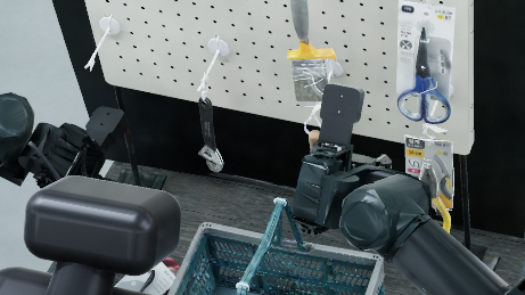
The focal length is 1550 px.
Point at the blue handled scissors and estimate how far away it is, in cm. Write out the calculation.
Location: (433, 64)
Endpoints: (397, 60), (451, 63)
Size in the image = √((451 - 397)² + (63 - 60)²) = 54 px
True size ≈ 7.5 cm
Depth = focal length × true size / size in the image = 1550 × 7.5 / 54 = 215.3 cm
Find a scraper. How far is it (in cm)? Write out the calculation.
Location: (308, 66)
Endpoints: (288, 52), (334, 52)
Size in the image = 334 - 288 = 46 px
True size ≈ 6.4 cm
Depth = focal length × true size / size in the image = 1550 × 6.4 / 46 = 215.7 cm
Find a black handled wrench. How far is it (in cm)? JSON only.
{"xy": [206, 115], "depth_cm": 231.6}
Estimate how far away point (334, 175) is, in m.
1.891
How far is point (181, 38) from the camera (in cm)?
233.5
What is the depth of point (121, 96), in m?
2.516
